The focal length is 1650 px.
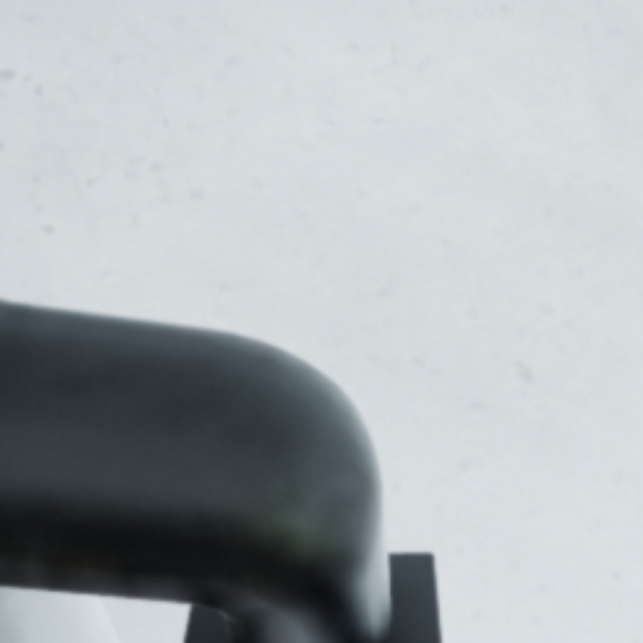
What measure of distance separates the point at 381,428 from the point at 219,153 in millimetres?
95

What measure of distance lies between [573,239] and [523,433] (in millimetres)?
64

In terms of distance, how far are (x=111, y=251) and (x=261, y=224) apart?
0.132ft

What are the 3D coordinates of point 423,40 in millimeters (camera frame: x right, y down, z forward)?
(30, -81, 486)

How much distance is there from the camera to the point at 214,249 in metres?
0.44

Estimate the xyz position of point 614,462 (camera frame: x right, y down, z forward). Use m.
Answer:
(0.073, 0.035, 0.410)

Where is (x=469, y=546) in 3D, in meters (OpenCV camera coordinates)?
(0.036, 0.054, 0.393)

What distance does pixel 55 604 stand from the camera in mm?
211

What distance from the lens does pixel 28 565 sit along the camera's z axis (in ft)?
0.50

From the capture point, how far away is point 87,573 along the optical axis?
0.15m

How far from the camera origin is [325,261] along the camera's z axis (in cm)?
43.8

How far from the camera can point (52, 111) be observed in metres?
0.46

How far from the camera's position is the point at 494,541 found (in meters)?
0.39

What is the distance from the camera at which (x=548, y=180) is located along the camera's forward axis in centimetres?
46.0

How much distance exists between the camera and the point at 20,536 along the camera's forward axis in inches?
5.89
